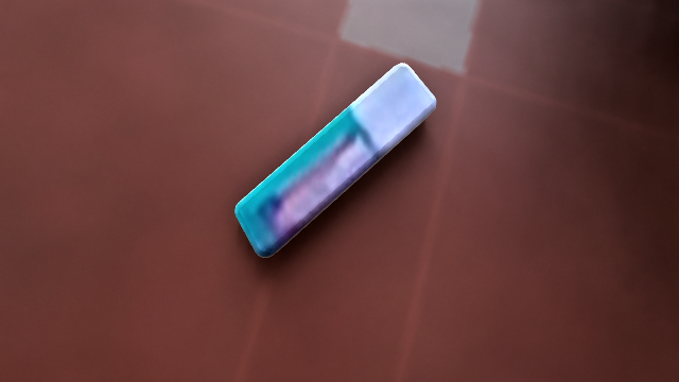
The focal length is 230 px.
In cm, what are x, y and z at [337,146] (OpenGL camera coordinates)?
(-0.1, 1.9, -9.7)

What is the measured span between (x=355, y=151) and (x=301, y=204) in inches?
1.25

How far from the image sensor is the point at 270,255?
93 mm

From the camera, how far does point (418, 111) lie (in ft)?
0.33

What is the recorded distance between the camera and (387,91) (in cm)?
10.1

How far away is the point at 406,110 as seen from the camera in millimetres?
100

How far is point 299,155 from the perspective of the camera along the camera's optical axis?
3.79 inches

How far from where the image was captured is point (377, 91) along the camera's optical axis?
0.329ft

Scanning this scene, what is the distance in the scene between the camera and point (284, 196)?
94 millimetres

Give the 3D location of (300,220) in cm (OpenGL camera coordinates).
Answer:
(-1.6, -1.2, -9.4)

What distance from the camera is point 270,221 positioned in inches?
3.66

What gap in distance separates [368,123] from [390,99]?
0.01 metres

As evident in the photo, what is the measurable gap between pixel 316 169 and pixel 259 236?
3.5 centimetres
